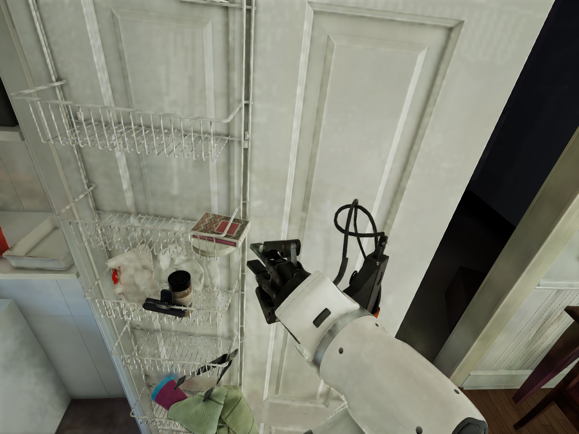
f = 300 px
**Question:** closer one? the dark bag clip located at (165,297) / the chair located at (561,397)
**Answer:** the dark bag clip

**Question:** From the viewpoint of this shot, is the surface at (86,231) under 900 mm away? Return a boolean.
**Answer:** true

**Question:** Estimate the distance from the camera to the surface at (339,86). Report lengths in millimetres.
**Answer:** 481 mm

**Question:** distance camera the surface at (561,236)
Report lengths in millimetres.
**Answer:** 1281 mm

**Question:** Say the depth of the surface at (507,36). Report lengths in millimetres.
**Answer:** 432 mm

